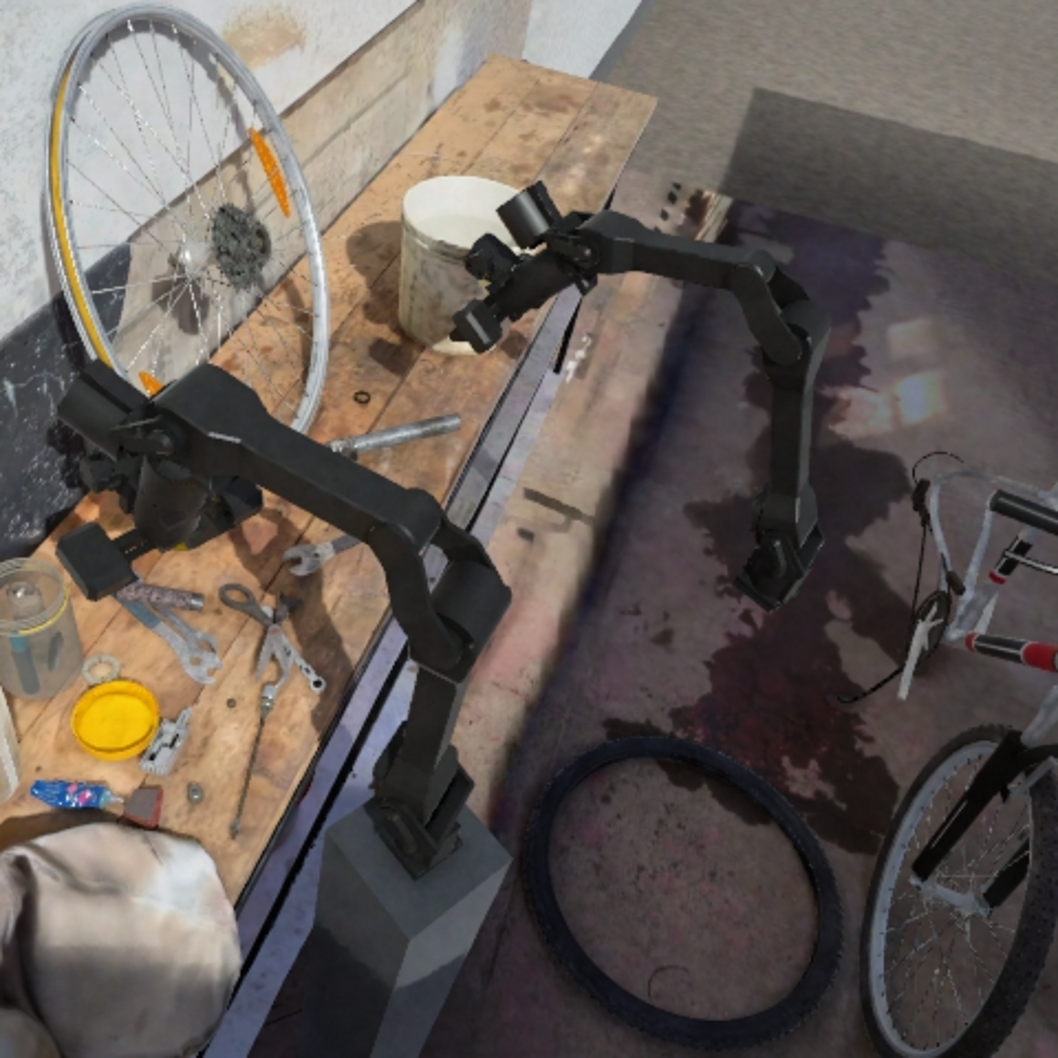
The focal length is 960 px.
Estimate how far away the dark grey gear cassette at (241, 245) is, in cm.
115.0
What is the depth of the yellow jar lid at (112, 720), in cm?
102.6
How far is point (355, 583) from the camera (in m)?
1.220
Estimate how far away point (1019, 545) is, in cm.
193.1
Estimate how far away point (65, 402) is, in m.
0.760
